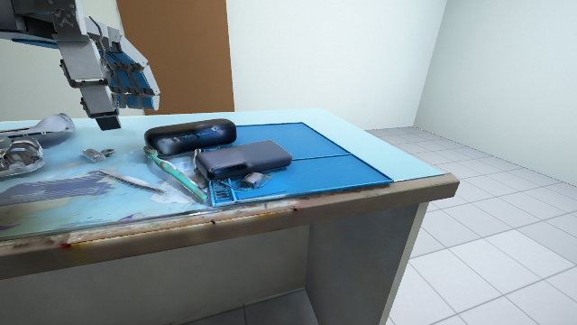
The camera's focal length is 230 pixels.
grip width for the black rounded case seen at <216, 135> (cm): 5.3
